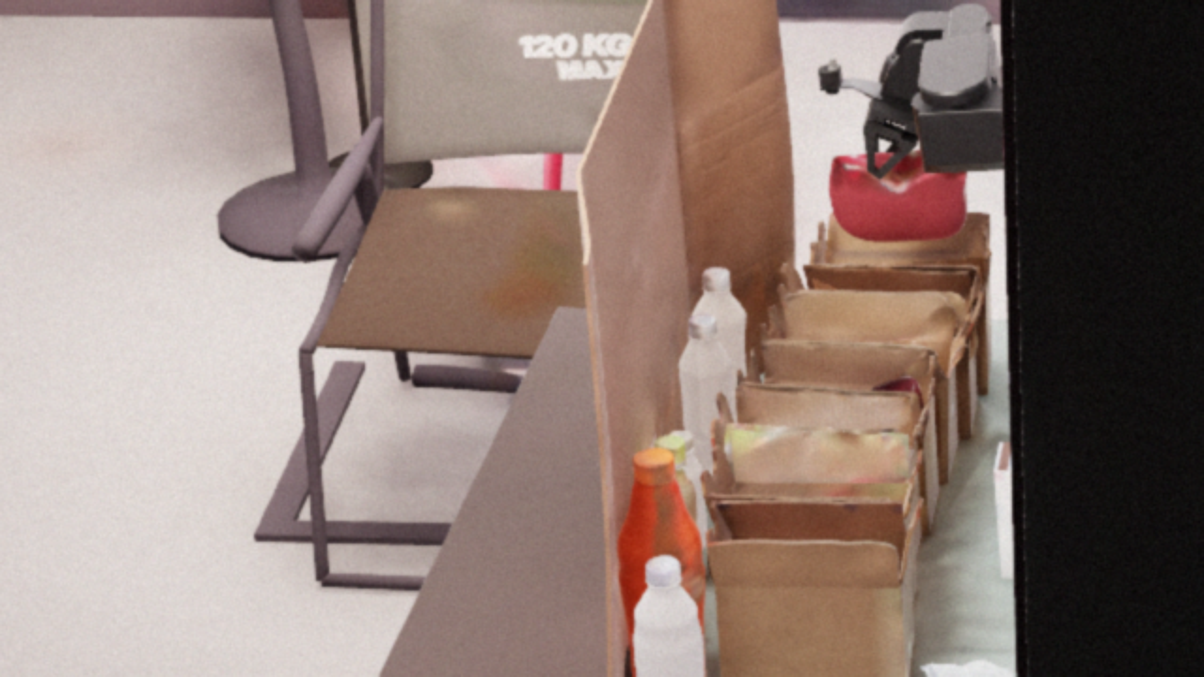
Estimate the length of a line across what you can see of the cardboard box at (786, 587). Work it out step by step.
Physical size ≈ 22.1 cm
Opposite edges: (714, 587), (912, 587)
Size in the image = 912 − 714 = 198 px
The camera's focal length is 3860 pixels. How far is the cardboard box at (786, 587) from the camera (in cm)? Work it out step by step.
Depth = focal length × physical size ÷ size in the image = 3860 × 22.1 ÷ 198 = 430.8 cm
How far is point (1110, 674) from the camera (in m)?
2.893
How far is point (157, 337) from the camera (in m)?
6.306
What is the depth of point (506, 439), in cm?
483.6
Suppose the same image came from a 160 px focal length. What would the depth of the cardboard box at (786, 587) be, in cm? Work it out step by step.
Depth = focal length × physical size ÷ size in the image = 160 × 22.1 ÷ 198 = 17.9 cm
